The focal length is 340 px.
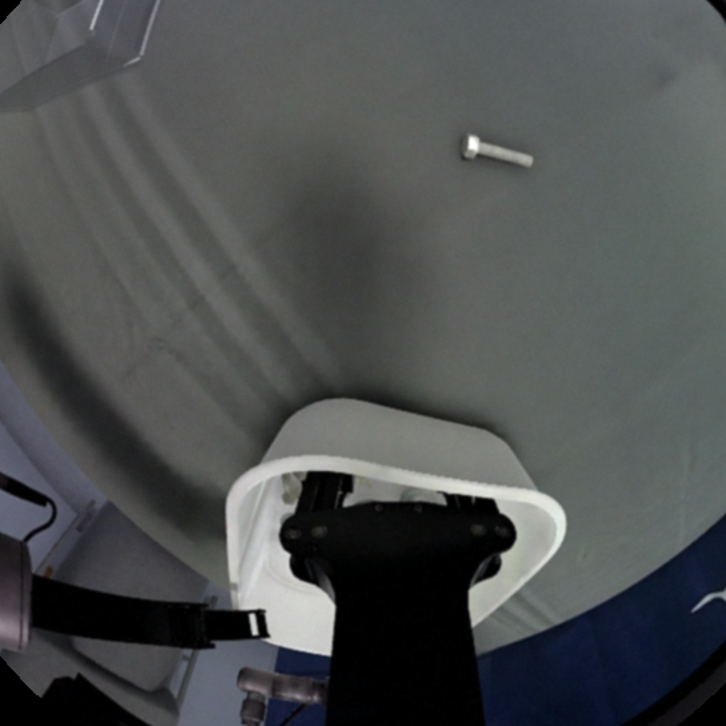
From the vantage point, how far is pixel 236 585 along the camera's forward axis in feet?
0.528

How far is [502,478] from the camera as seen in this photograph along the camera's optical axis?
131 mm

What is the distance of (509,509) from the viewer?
0.181 meters

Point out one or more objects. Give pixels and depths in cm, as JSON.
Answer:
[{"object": "bolt", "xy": [487, 150], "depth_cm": 11.5}]

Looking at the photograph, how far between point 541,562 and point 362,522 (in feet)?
0.343

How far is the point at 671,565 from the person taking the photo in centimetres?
26.9

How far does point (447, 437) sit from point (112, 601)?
0.187 metres

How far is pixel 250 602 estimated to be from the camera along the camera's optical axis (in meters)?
0.209

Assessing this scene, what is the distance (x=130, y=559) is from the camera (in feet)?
0.803

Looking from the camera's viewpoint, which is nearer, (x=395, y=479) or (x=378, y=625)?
(x=378, y=625)

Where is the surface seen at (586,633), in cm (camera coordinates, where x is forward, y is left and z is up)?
(29.0, -30.2, -38.6)

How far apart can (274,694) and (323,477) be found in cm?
10.2

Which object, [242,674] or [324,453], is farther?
[324,453]

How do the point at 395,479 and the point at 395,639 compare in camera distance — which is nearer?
the point at 395,639

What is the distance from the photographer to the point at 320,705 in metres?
0.404

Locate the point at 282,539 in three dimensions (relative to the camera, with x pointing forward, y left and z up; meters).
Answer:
(0.112, 0.030, -0.066)

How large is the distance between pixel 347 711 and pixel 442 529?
7.5cm

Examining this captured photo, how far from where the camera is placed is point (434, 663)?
0.226 feet
